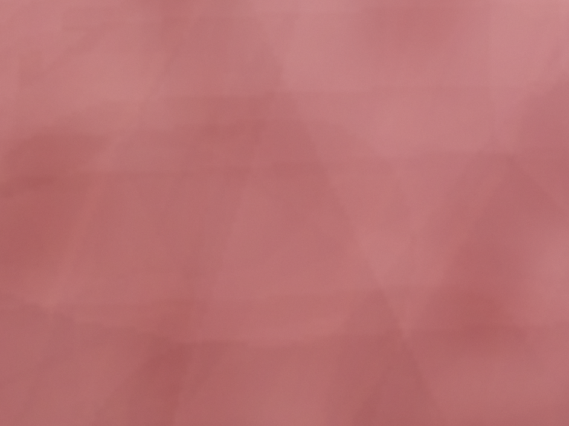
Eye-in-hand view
How far does the point at column 97, row 385 lie from the point of view of this shot? A rough figure will do. Spell it out. four centimetres
Along the viewing direction, how far away is the point at column 379, row 306? A rough figure will do. Spell it out. four centimetres
does the camera sit more than 2 centimetres from the point at column 5, row 413 yep
How far is the point at column 162, row 120 from where the picture was taken? A rough figure will do. Spell it out. four centimetres
Does the point at column 248, row 76 sit beyond the 2 centimetres mark from the camera? yep
Next, the distance between the point at column 523, row 311 and the point at column 22, row 267. A rough figure will do. Spell it out. two centimetres
